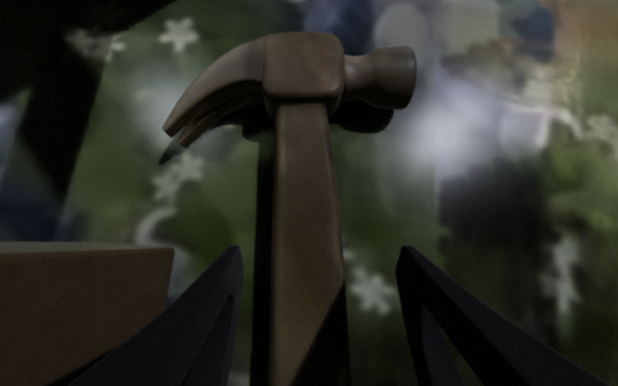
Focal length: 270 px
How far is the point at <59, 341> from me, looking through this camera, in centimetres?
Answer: I'd say 7.4 centimetres.
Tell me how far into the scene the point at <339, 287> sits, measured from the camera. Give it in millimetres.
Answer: Looks like 112 millimetres.
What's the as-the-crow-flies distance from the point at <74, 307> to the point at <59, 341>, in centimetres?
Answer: Looks like 0.9 centimetres.
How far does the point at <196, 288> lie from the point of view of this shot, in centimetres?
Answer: Somewhere near 6.6 centimetres.
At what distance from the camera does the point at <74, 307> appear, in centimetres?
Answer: The camera is 7.8 centimetres from the point at <74, 307>.
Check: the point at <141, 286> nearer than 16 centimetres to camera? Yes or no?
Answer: yes
